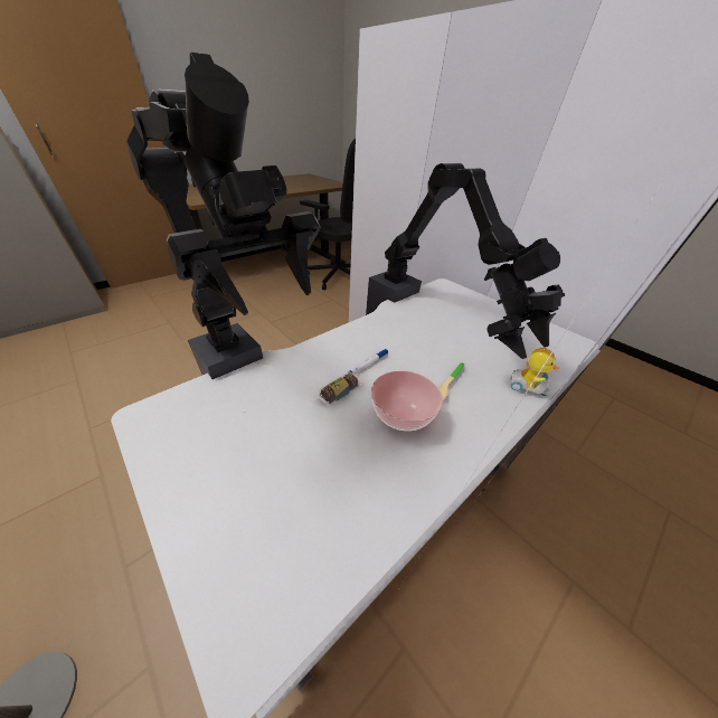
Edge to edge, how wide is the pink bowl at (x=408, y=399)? 5.8 inches
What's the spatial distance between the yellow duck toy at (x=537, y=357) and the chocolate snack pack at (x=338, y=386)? 18.1 inches
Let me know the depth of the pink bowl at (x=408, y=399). 26.5 inches
